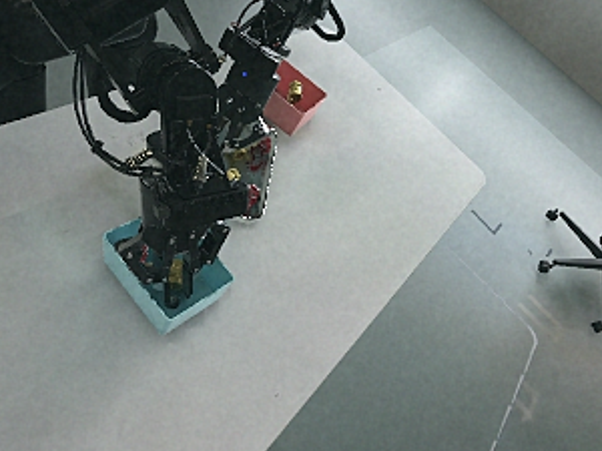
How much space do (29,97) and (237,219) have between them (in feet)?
1.48

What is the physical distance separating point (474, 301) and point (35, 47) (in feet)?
5.93

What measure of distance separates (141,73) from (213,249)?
0.748 ft

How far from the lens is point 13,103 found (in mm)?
815

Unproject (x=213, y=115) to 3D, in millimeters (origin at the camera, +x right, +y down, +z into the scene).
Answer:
(-82, -104, 441)

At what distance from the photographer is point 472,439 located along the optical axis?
5.105ft

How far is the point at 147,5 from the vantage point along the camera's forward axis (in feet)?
1.31

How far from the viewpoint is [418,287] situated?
1.86 metres

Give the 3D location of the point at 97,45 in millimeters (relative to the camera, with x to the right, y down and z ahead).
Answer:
(-168, -148, 386)

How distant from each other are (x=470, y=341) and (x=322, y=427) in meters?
0.78

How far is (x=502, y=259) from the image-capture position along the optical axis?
7.183 feet

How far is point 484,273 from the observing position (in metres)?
2.08

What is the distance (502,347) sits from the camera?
186.1cm

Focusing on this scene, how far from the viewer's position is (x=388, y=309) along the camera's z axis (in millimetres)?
1731

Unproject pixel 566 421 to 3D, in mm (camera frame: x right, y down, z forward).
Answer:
(1091, 810, 1776)

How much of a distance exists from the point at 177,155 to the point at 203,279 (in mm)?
274

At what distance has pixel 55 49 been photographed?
0.77 metres

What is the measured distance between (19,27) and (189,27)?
1.475 ft
